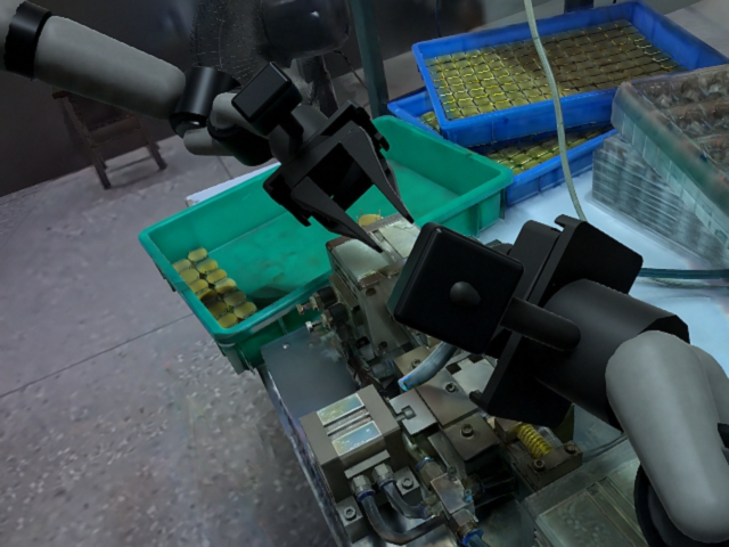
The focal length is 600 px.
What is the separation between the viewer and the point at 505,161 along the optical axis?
911 mm

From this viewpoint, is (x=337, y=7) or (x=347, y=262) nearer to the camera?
(x=347, y=262)

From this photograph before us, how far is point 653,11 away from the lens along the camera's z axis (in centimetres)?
105.8

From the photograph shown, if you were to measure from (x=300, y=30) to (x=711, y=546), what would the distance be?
1.353 meters

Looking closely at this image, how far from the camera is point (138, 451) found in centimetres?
155.8

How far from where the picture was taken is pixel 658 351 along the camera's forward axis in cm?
23.5

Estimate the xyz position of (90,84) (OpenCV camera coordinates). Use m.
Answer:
(-0.245, -0.169, 0.536)

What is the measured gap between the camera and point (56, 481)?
5.030ft

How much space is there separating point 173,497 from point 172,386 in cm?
36.7

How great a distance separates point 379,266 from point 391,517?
0.740 ft

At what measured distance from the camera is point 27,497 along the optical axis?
151.1cm

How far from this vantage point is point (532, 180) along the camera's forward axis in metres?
0.843

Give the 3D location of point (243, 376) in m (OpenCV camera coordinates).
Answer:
(-0.344, 0.292, 1.696)

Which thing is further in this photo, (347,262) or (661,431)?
(347,262)

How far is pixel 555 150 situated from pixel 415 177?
21.5cm

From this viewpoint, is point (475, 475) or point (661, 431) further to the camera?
point (475, 475)

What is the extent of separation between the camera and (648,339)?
0.241m
